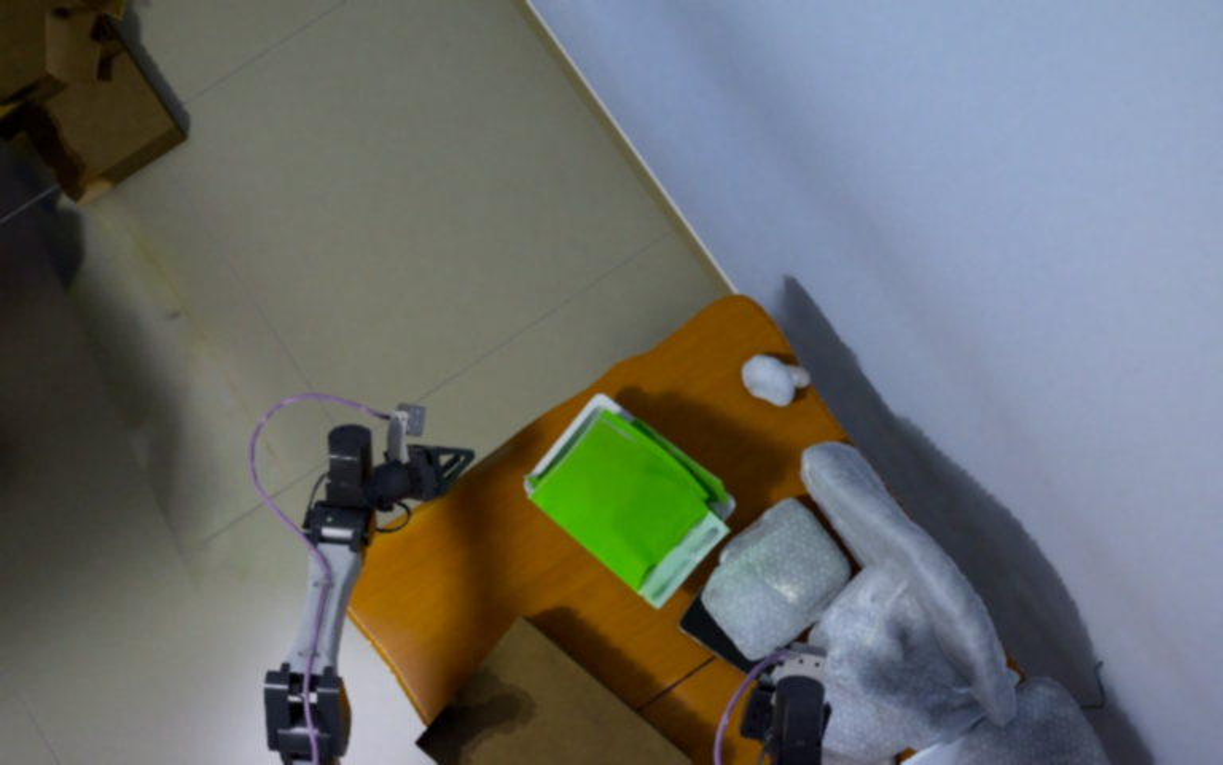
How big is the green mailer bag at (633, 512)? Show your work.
Actual span ~ 24.4 cm
Edges: (566, 454), (695, 566)
Span in the image = sqrt((695 - 566)**2 + (566 - 454)**2) = 171 px
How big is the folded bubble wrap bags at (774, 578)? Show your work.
Actual span ~ 19.9 cm
Edges: (719, 624), (827, 535)
Span in the image = sqrt((827 - 719)**2 + (624 - 535)**2) = 140 px
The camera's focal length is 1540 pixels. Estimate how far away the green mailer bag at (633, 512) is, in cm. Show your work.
Distance = focal length * actual span / span in the image = 1540 * 24.4 / 171 = 219.7 cm
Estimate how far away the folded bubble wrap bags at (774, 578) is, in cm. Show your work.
Distance = focal length * actual span / span in the image = 1540 * 19.9 / 140 = 218.9 cm
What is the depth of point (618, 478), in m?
2.181
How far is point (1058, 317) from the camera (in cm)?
157.9
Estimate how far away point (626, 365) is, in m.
2.344
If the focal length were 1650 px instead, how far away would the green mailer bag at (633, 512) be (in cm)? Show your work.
Distance = focal length * actual span / span in the image = 1650 * 24.4 / 171 = 235.4 cm
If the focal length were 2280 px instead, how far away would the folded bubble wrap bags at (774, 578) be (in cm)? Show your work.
Distance = focal length * actual span / span in the image = 2280 * 19.9 / 140 = 324.1 cm
